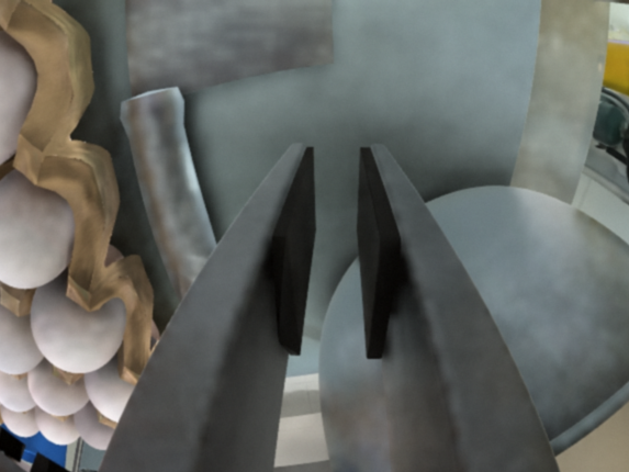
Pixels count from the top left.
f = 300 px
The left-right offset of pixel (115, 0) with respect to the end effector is 0.085 m to the left.
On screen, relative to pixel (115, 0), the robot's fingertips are lower.
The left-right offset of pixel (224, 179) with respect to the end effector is 0.049 m to the left.
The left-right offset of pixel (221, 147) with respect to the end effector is 0.048 m to the left.
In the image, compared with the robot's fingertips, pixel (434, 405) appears lower.
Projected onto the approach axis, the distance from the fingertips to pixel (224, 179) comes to 0.032 m.
